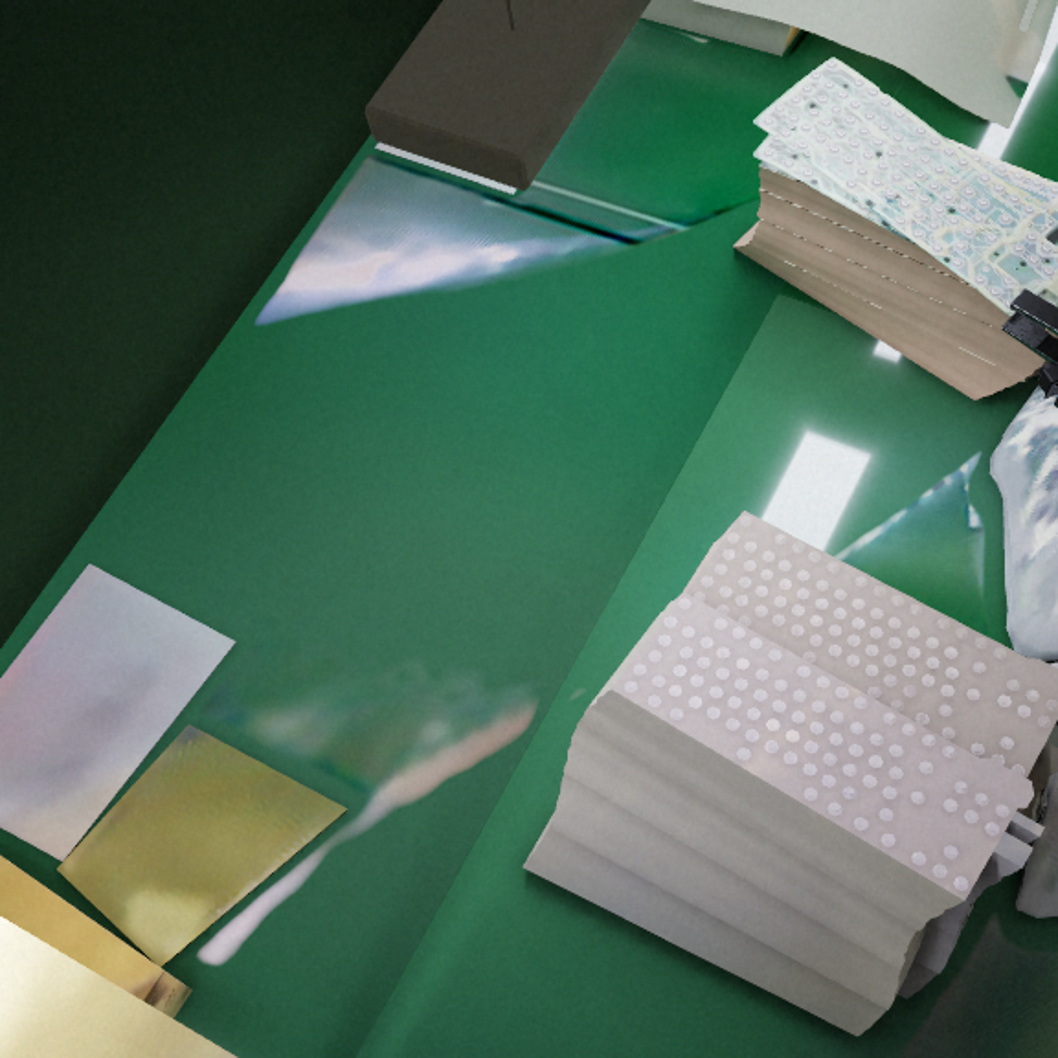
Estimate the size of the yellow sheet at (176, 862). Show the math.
Physical span: about 21.6 cm
Opposite edges: (115, 927), (267, 767)
Apparent span = sqrt((267 - 115)^2 + (927 - 767)^2) = 221 px
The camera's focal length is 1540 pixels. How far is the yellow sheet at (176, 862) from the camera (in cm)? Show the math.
Distance = focal length * physical span / apparent span = 1540 * 21.6 / 221 = 150.5 cm
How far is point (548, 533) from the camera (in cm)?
169.5
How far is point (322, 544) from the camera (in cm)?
172.5
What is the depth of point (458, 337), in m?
1.837
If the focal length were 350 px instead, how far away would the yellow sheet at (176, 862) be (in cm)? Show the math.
Distance = focal length * physical span / apparent span = 350 * 21.6 / 221 = 34.2 cm
